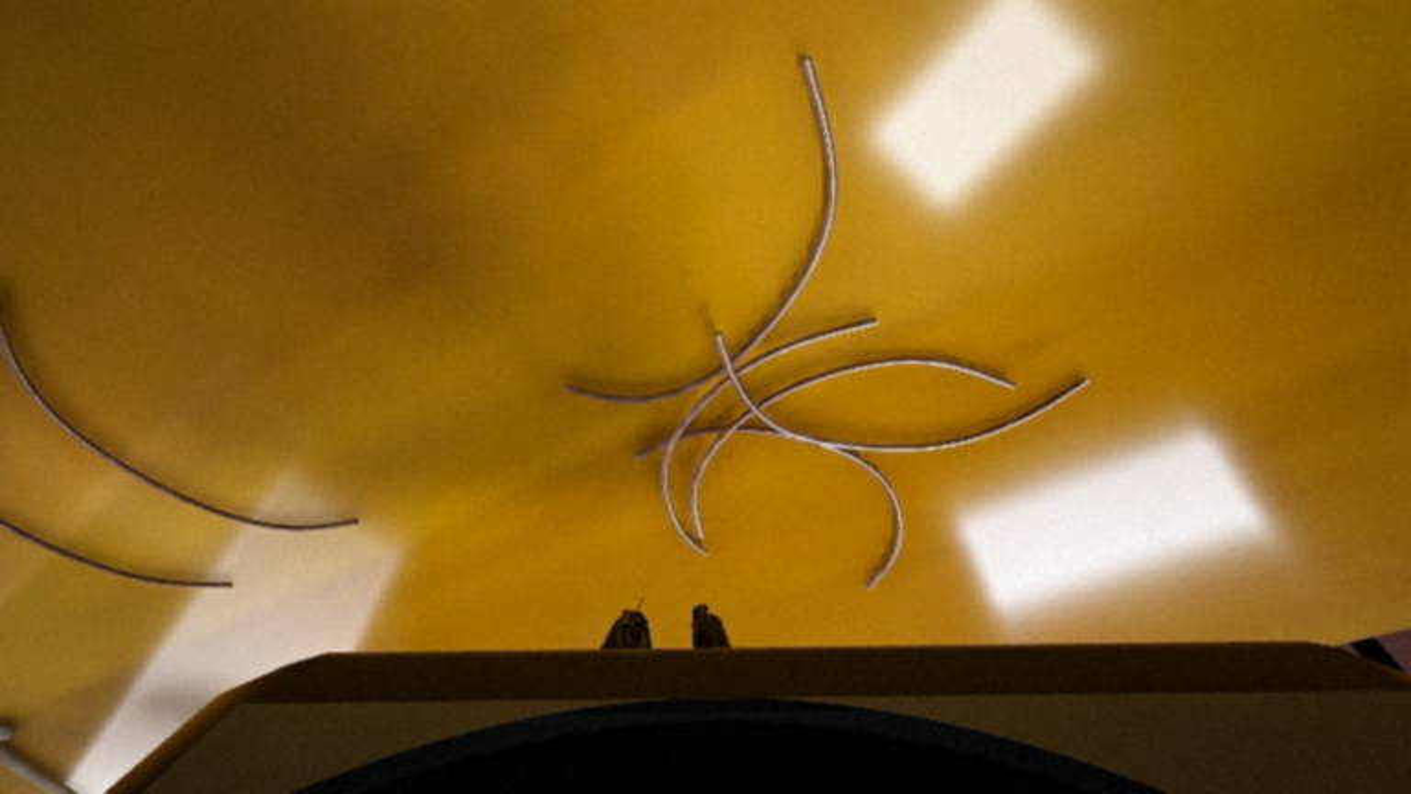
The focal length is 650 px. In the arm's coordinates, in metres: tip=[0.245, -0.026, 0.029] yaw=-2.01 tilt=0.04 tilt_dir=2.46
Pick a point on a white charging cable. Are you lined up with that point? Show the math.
White charging cable: pixel (4, 758)
Going straight down, the gripper lands at: (679, 478)
Error right in the image ≈ -0.255 m
Error up in the image ≈ -0.148 m
Image right, in the arm's axes = (cos(yaw), sin(yaw)) = (cos(-2.01), sin(-2.01)) = (-0.425, -0.905)
Image up, in the arm's axes = (-sin(yaw), cos(yaw)) = (0.905, -0.425)
Move = error right × image right + error up × image up = -0.255 × (-0.425, -0.905) + (-0.148) × (0.905, -0.425) = (-0.026, 0.294) m
Target = tip + move = (0.245, -0.026) + (-0.026, 0.294) = (0.219, 0.268) m
Length of the move = √((-0.026)² + 0.294²) = 0.295 m
Lined up (within 0.02 m)? 0.295 ≥ 0.02, so no
